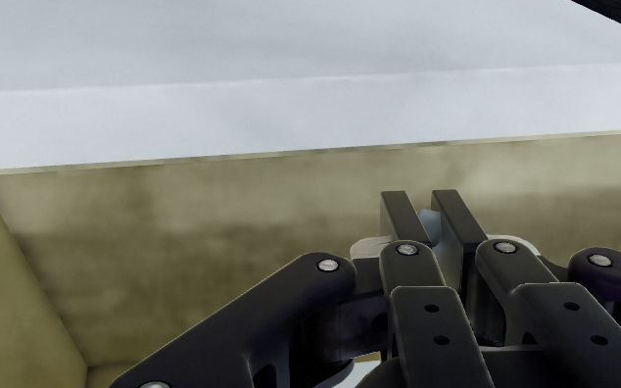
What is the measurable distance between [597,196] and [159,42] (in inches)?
12.46

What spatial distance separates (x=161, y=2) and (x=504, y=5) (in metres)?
0.073

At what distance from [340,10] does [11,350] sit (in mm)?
258

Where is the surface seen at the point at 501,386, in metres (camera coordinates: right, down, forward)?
(0.030, 0.030, 0.090)

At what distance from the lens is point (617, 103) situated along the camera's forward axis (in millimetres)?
120

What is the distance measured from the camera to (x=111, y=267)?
0.334 meters

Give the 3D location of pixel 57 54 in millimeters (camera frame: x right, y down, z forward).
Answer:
(-46, -26, 104)

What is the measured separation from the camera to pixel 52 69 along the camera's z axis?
102mm

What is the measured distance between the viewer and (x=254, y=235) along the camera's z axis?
0.330m

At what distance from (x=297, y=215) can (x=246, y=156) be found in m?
0.189

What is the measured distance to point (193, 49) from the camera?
108mm

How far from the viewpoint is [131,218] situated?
30.3 cm

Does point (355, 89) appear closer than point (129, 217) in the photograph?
Yes

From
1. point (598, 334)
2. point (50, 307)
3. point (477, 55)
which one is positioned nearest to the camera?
point (598, 334)

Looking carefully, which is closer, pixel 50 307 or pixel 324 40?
pixel 324 40

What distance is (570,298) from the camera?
100 mm

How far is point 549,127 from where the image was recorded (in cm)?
12.3

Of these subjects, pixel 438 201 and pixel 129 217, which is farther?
pixel 129 217

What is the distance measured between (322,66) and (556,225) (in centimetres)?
30.7

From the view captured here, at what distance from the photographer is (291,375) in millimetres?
123

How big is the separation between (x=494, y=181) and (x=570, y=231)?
90 mm

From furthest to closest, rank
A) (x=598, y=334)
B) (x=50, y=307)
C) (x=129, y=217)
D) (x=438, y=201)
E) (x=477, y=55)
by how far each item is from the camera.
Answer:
(x=50, y=307)
(x=129, y=217)
(x=438, y=201)
(x=477, y=55)
(x=598, y=334)

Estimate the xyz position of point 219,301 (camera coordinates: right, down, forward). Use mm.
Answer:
(-60, 71, 380)
